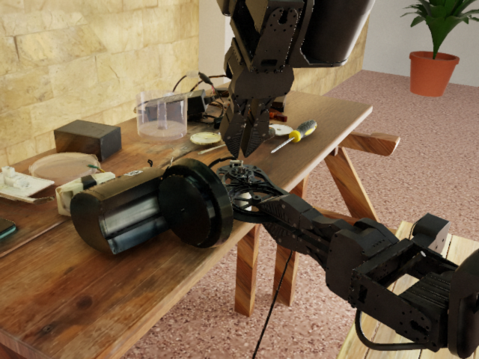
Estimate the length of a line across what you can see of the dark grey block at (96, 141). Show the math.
Physical size ~ 13.1 cm
Edges: (53, 134), (121, 146)
Apparent size = sqrt((121 - 53)**2 + (146 - 134)**2) = 69 px
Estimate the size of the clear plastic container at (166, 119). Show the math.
Physical size ~ 11.0 cm
Edges: (136, 115), (186, 115)
Apparent size = 186 - 136 = 50 px
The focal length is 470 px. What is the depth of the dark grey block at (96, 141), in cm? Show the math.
Depth = focal length * physical size / apparent size = 470 * 13.1 / 69 = 89.2 cm
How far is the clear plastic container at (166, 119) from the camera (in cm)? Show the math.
Depth = focal length * physical size / apparent size = 470 * 11.0 / 50 = 103.4 cm
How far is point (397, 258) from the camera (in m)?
0.522
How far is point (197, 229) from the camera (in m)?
0.615
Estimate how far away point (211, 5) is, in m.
2.162
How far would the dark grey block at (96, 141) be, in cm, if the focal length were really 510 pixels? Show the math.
Depth = focal length * physical size / apparent size = 510 * 13.1 / 69 = 96.8 cm
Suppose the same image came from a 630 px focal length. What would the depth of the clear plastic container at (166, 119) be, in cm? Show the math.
Depth = focal length * physical size / apparent size = 630 * 11.0 / 50 = 138.6 cm
